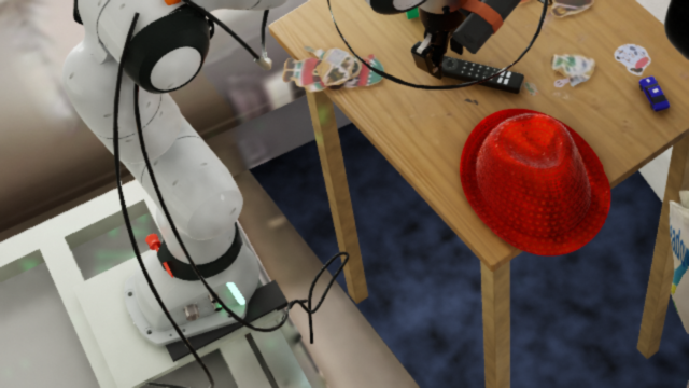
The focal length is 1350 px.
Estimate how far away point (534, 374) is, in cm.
290.2
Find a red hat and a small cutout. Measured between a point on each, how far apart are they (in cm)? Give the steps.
Red hat: pixel (530, 186), depth ~ 194.7 cm
Small cutout: pixel (337, 61), depth ~ 220.6 cm
Gap in the image plane ~ 34.8 cm
Depth gap = 220.6 - 194.7 = 25.9 cm
Distance = sqrt(gap in the image plane**2 + depth gap**2) = sqrt(34.8**2 + 25.9**2) = 43.4 cm
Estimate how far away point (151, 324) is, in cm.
217.0
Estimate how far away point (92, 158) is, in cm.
286.8
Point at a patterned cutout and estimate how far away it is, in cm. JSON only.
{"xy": [312, 83], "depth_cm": 219.5}
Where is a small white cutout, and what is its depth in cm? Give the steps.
Pixel: (574, 68)
Edges: (550, 60), (592, 75)
Apparent size = sqrt((592 - 550)**2 + (75 - 60)**2) = 45 px
True size ~ 7.2 cm
Distance = focal length * true size / apparent size = 1350 * 7.2 / 45 = 216.0 cm
